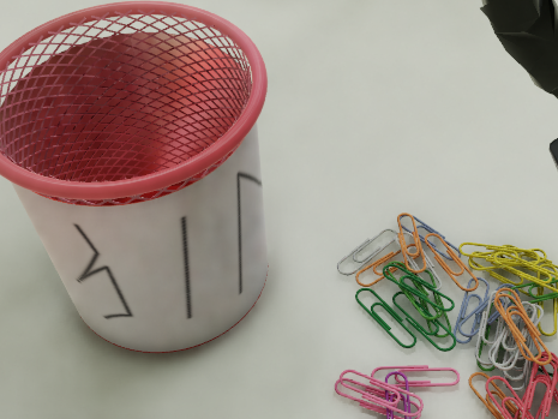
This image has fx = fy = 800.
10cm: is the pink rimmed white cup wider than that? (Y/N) N
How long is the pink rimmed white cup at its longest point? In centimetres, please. 13cm
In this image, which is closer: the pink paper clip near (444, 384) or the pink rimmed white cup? The pink rimmed white cup
